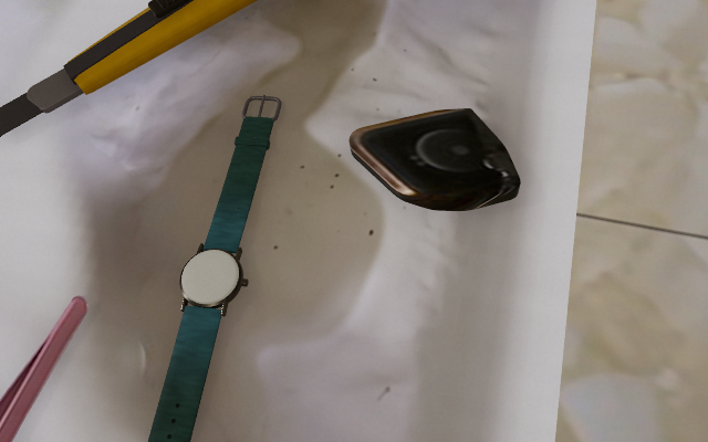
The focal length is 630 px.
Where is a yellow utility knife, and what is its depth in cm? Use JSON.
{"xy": [151, 42], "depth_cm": 28.2}
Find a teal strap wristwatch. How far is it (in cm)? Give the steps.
Location: (215, 271)
Edge pixels: (189, 260), (248, 282)
Size in pixels = √((248 − 189)² + (282 − 260)²) = 63 px
True size ≈ 2.4 cm
Depth = focal length × true size ÷ size in pixels = 630 × 2.4 ÷ 63 = 24.0 cm
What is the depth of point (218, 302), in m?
0.22
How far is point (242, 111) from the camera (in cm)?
27.0
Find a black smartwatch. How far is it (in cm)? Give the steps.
Location: (447, 169)
Edge pixels: (376, 177), (505, 148)
Size in pixels = √((505 − 376)² + (177 − 148)²) = 132 px
True size ≈ 5.0 cm
Depth = focal length × true size ÷ size in pixels = 630 × 5.0 ÷ 132 = 23.9 cm
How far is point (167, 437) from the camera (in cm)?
20.7
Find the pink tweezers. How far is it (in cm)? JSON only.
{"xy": [55, 346], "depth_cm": 22.5}
